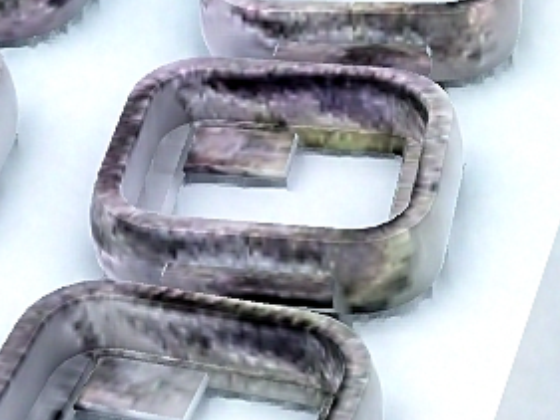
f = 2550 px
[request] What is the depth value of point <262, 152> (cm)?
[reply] 37.1
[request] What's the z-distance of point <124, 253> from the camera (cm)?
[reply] 34.7
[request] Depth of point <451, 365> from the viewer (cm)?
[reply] 33.8
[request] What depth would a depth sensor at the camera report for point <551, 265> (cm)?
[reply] 35.3
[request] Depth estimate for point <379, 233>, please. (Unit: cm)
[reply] 34.0
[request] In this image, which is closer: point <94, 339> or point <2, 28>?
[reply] point <94, 339>
